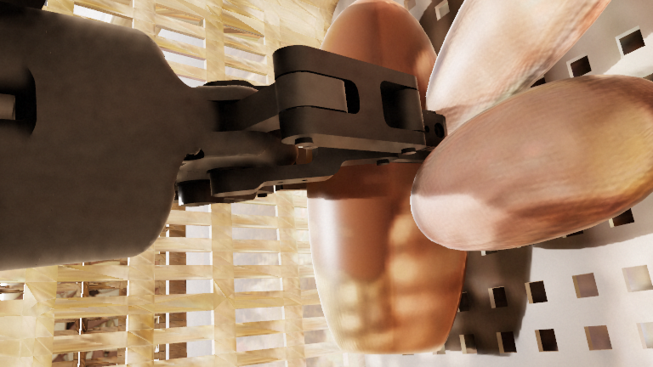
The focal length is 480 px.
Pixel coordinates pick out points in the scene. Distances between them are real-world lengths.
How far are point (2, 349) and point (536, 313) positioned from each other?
0.213 m

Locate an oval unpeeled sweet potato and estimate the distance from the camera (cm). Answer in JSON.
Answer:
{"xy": [542, 159], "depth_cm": 15.6}

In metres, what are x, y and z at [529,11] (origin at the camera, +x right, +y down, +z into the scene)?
(0.072, -0.061, 0.171)

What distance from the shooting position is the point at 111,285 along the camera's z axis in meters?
0.481

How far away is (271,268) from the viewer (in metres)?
0.265

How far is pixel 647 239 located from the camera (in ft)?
0.549

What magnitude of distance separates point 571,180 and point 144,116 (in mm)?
130

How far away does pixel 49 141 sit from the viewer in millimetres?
113

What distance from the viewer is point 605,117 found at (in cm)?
14.7

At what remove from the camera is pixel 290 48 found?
4.97 inches

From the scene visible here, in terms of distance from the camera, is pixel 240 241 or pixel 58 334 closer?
pixel 240 241

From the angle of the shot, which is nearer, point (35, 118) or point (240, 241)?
point (35, 118)

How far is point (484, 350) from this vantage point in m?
0.216

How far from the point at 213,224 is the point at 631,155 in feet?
0.617

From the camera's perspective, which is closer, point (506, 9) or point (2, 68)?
point (2, 68)

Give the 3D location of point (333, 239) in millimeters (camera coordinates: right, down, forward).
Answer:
(3, 25, 216)

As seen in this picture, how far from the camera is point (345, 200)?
0.214 m

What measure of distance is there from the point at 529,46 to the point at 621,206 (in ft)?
0.214
